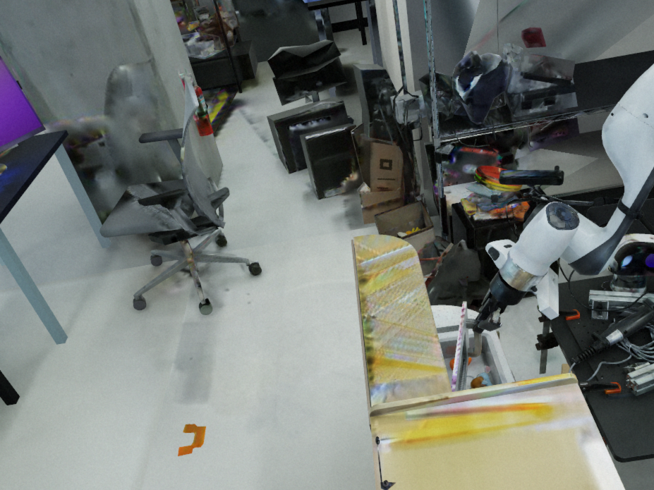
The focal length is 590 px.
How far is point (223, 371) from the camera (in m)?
2.702
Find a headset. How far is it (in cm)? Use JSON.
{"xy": [641, 249], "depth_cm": 156.3}
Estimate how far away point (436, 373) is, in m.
1.186
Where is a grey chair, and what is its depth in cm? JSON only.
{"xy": [187, 193], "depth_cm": 264.9}
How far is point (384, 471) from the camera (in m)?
1.005
